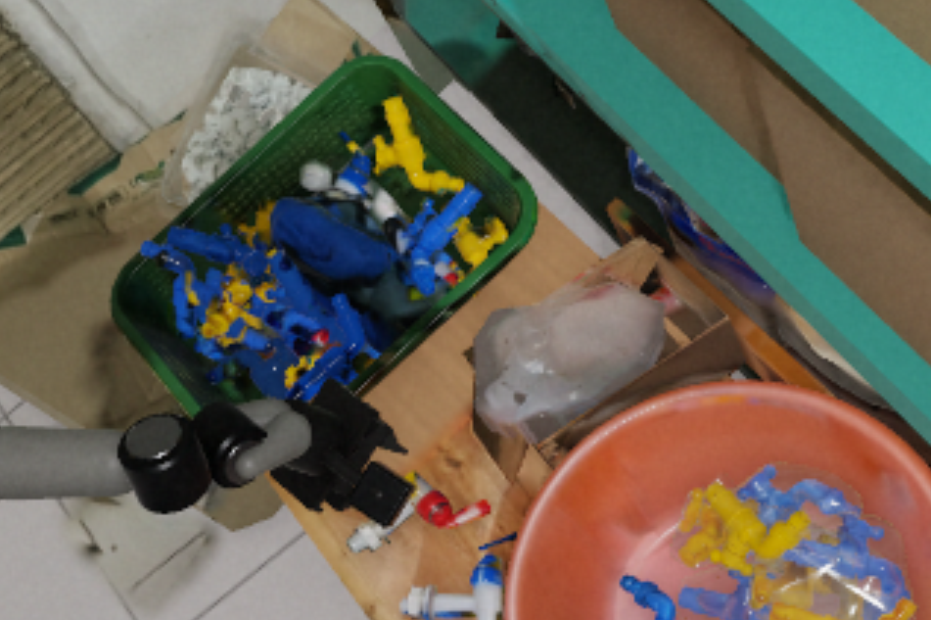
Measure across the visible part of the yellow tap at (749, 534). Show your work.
Real span ≈ 6.3 cm
Endpoints: (733, 572), (763, 505)
Span in pixels = sqrt((763 - 733)^2 + (572 - 505)^2) = 73 px
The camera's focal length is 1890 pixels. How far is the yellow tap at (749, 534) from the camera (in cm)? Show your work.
Distance from the camera = focal length * real span / span in pixels = 1890 * 6.3 / 73 = 163.1 cm
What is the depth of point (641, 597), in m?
1.629
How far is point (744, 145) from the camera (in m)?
1.398
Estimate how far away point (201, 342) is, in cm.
186.1
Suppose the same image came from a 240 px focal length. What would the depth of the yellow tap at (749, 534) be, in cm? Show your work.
Distance from the camera = focal length * real span / span in pixels = 240 * 6.3 / 73 = 20.7 cm
